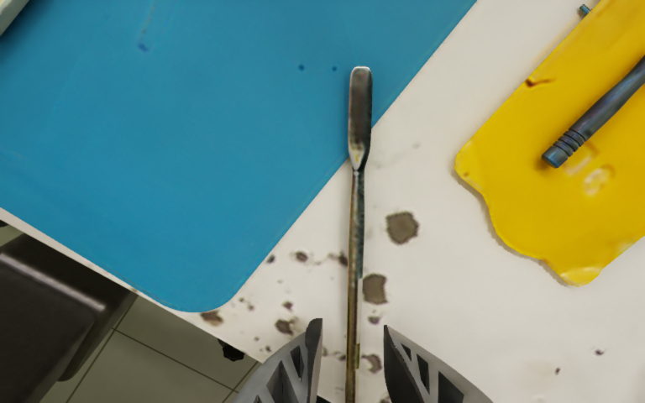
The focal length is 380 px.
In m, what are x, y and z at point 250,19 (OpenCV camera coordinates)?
(-0.020, -0.051, 0.106)

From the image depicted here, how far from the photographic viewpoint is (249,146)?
11.9cm

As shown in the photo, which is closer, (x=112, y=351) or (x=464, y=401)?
(x=464, y=401)

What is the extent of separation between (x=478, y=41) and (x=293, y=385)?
10.9cm

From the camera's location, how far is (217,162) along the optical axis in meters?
0.121

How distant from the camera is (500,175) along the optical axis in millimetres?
122

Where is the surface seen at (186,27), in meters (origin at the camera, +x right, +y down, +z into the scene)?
(-0.039, -0.049, 0.107)

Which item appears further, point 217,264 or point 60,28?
point 217,264

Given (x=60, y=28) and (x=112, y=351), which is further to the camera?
(x=112, y=351)

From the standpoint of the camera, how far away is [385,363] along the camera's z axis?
0.415 feet

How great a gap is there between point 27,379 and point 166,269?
9.65 inches

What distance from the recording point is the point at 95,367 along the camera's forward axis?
1182 millimetres

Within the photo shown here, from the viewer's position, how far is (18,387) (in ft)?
0.897

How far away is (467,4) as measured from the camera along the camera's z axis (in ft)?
0.346

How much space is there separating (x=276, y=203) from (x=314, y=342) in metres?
0.046

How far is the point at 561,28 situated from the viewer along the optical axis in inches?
4.31

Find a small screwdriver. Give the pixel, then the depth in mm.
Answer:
(561, 154), 113 mm

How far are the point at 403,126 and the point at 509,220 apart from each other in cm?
4.9
